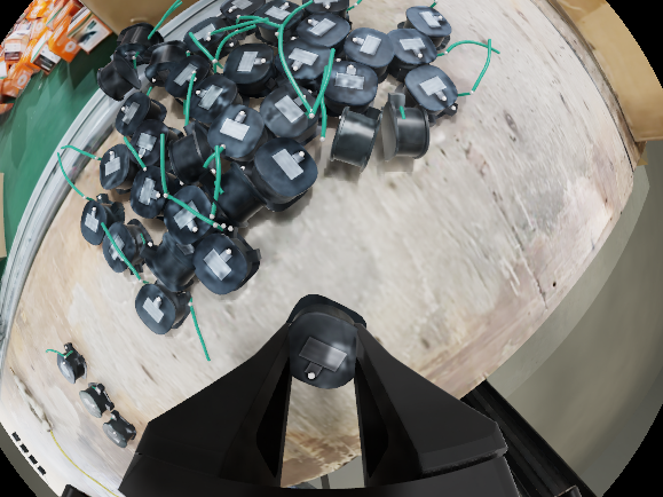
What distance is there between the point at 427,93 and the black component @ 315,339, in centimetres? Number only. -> 15.0
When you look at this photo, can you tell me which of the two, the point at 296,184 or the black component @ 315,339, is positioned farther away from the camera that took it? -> point at 296,184
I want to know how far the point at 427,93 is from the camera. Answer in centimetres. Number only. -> 13.3
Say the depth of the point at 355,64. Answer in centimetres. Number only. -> 13.1
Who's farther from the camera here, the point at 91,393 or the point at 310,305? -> point at 91,393
